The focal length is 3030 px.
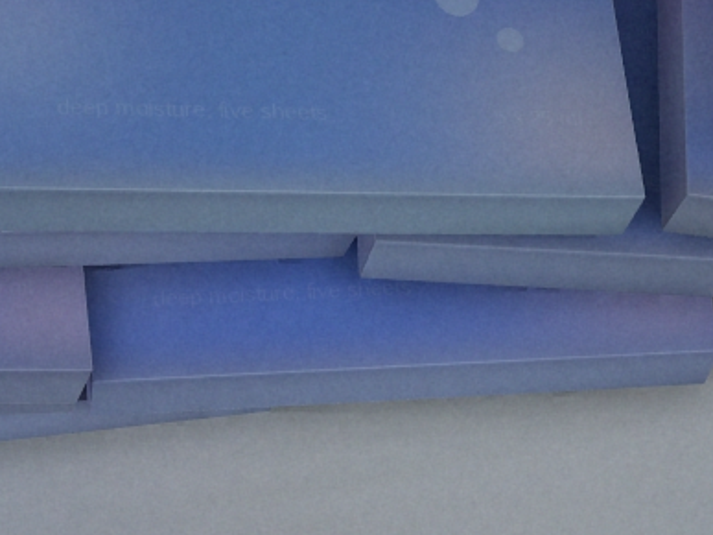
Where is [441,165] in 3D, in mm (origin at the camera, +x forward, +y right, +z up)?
(651, 18, 22)

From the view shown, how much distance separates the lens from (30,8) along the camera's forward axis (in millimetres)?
646

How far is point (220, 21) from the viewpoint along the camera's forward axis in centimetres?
65.5

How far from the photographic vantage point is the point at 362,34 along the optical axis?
0.66m

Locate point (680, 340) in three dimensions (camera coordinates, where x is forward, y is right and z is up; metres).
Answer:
(0.687, 0.074, -0.017)

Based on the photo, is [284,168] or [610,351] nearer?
[284,168]

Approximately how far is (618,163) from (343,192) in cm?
6.3

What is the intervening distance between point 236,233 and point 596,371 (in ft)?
0.29

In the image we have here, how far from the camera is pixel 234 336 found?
0.68 metres

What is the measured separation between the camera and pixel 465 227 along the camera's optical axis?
2.174ft

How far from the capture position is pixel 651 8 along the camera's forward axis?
0.71m

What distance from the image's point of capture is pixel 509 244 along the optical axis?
2.192 feet

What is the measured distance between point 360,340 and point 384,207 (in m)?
0.04

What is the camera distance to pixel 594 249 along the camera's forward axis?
672 millimetres

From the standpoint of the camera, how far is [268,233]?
66.8cm

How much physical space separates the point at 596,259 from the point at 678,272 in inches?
0.82

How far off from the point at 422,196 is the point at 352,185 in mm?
16

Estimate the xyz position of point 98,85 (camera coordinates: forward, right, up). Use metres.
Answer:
(0.641, -0.054, 0.038)
